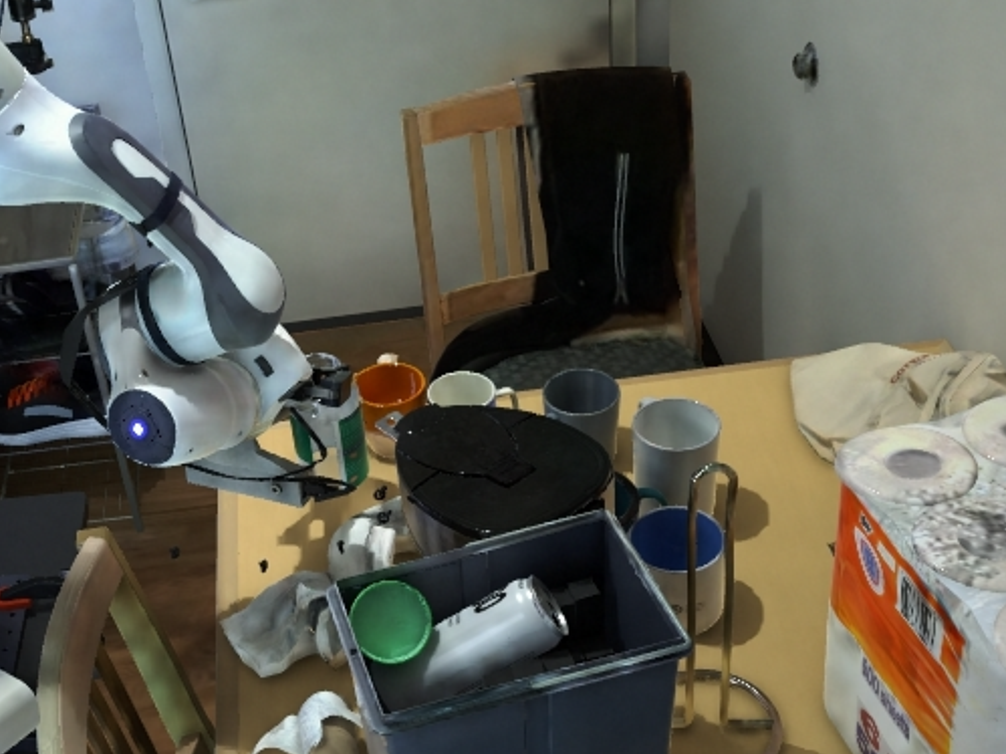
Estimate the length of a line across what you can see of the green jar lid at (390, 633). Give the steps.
True size ≈ 6.0 cm
Edges: (390, 580), (390, 663)
Apparent size = 663 − 580 = 83 px
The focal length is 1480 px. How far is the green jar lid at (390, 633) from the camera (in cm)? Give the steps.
Distance = focal length × true size / apparent size = 1480 × 6.0 / 83 = 107.0 cm
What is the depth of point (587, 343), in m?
2.402
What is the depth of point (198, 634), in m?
2.649
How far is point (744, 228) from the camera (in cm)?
266.7
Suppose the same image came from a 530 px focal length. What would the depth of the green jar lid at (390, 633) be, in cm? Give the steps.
Distance = focal length × true size / apparent size = 530 × 6.0 / 83 = 38.3 cm
